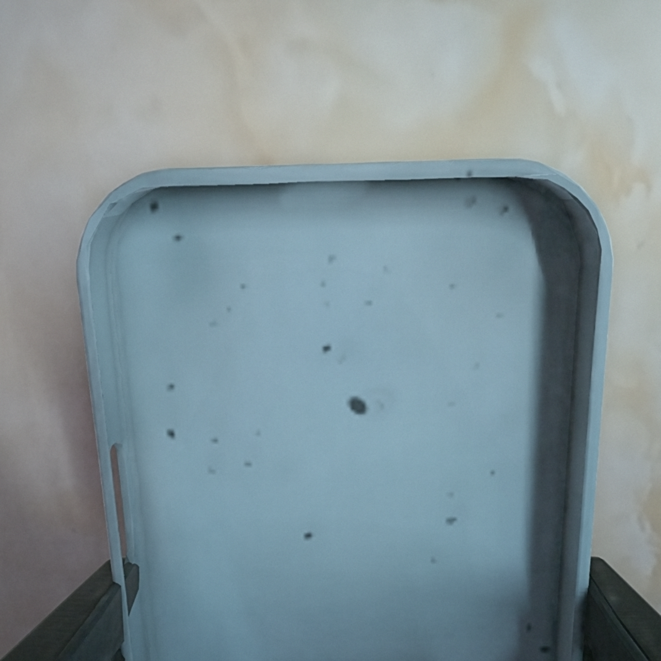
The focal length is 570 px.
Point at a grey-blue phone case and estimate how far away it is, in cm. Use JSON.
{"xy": [369, 497], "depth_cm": 9.5}
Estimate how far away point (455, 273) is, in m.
0.087
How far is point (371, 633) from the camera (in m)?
0.101
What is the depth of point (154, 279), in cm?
8.9
